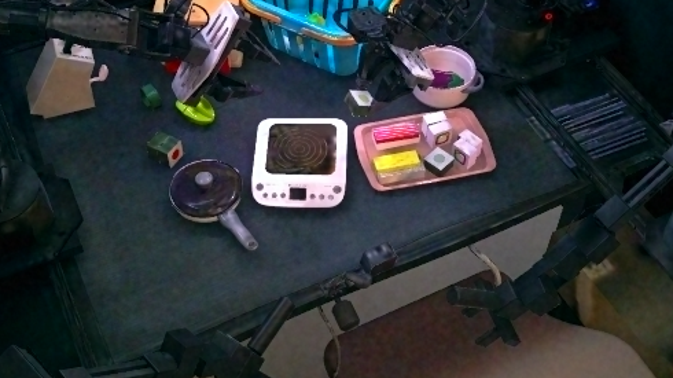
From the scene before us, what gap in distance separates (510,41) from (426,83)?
337 mm

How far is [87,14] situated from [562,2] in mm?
925

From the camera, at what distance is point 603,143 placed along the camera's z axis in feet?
5.019

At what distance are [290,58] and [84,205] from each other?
0.479 m

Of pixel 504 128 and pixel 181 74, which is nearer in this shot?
pixel 181 74

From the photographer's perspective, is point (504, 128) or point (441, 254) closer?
point (441, 254)

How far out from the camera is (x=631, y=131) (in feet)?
5.079

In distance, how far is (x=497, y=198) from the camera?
4.765 feet

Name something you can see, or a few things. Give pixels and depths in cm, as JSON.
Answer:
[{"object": "white toy stove", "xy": [306, 157], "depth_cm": 146.2}, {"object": "dark pan lid", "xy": [209, 189], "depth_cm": 140.4}, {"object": "knife block", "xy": [59, 90], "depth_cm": 152.0}, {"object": "yellow block", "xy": [389, 167], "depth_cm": 144.8}]

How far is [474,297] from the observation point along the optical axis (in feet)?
3.680

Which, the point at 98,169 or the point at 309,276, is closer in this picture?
the point at 309,276

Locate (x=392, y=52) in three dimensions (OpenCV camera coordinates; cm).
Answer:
(8.4, -20.5, 132.5)

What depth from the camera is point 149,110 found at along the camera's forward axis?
157.6cm

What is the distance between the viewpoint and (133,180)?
1475mm

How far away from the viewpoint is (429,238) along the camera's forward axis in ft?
4.602

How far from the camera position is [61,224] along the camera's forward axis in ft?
4.508

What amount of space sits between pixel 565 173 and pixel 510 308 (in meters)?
0.407

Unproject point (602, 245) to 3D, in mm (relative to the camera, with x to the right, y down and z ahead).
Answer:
(333, 71, 1102)
